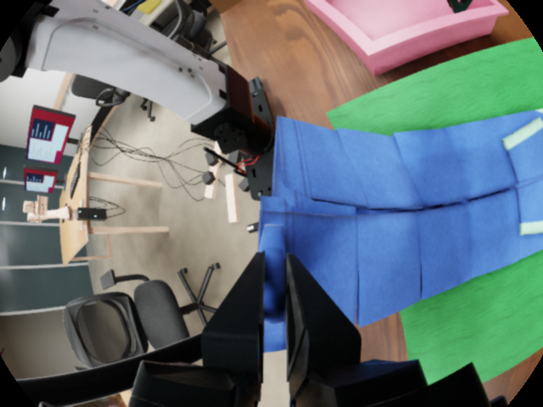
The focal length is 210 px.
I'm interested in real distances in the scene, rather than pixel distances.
The spot at (360, 206) and the spot at (176, 186) sit about 66.9 in from each other.
Of the spot at (400, 19) and the spot at (222, 211), nearest the camera position is the spot at (400, 19).
The camera is separated from the spot at (164, 393) by 0.9 in.
The distance from the camera to the spot at (360, 206) is 5.9 in.
The spot at (409, 181) is at a depth of 6.9 in.
The camera is separated from the spot at (176, 186) by 63.8 in.
Relative to the camera, the spot at (512, 181) sits at a depth of 5.1 in.
